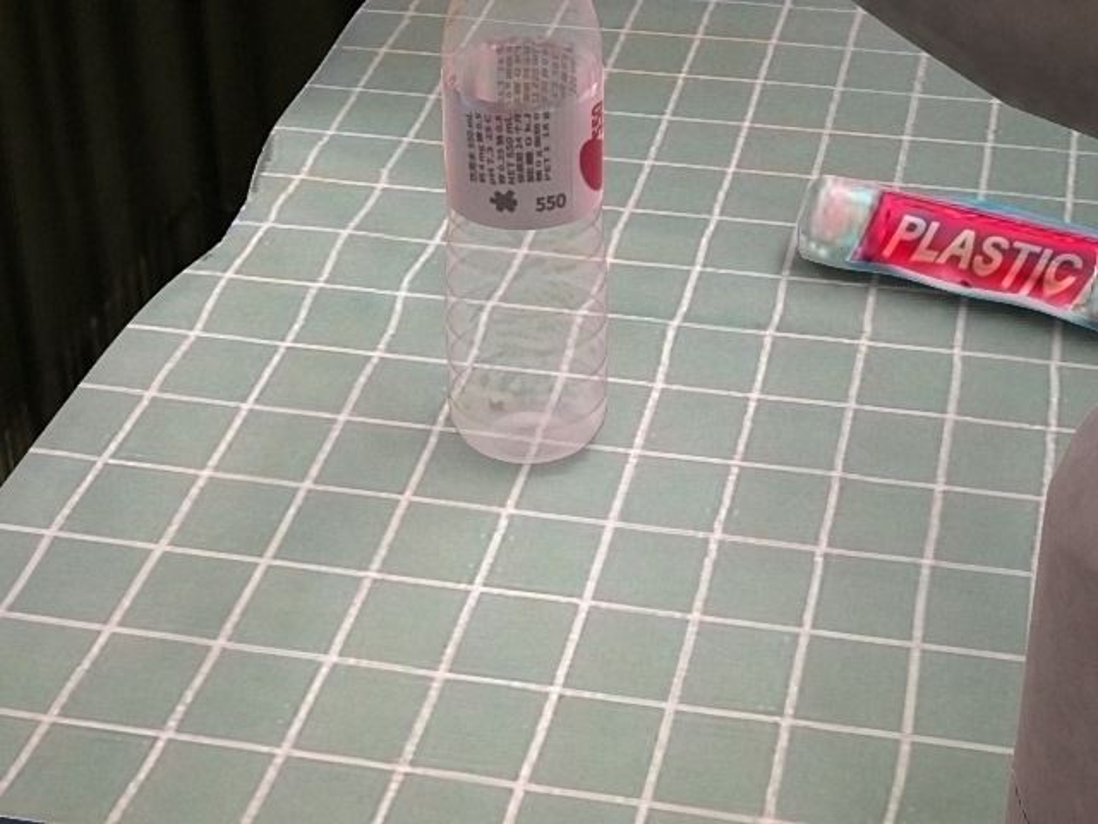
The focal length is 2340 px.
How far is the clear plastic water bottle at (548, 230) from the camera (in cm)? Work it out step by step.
Real size ≈ 5.6 cm
Edge pixels: (446, 232), (603, 230)
Size in the image = √((603 − 446)² + (232 − 230)²) = 157 px
Depth = focal length × real size ÷ size in the image = 2340 × 5.6 ÷ 157 = 83.5 cm
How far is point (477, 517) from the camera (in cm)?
84.5
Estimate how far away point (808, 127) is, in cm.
111.0
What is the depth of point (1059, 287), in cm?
93.7
